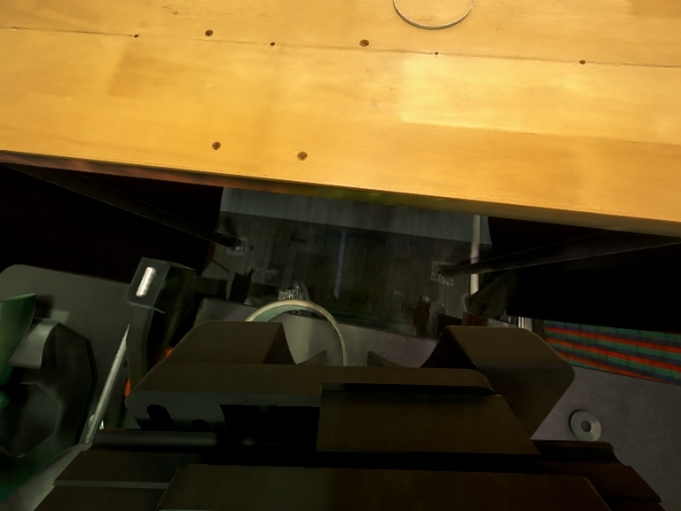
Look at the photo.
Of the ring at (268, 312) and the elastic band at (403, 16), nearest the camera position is the ring.
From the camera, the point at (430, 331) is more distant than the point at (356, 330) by 37 mm.
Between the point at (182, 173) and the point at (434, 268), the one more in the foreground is the point at (182, 173).
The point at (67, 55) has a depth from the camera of 217 mm.
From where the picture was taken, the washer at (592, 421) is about 149 mm away.
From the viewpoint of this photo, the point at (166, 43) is 214 mm away.
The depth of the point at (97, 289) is 187 mm.
